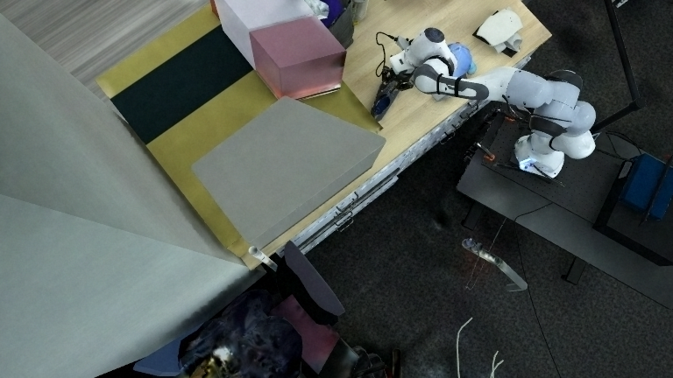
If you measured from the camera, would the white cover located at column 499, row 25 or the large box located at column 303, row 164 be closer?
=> The large box.
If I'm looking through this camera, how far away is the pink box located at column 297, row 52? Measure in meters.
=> 1.51 m.
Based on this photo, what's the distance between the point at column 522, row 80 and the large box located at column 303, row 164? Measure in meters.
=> 0.72 m.
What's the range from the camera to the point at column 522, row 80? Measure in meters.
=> 1.53 m.
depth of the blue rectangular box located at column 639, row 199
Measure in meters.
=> 2.07 m.
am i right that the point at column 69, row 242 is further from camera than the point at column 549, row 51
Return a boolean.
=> False
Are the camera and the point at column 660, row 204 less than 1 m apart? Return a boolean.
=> False
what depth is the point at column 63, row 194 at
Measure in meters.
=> 0.62 m.
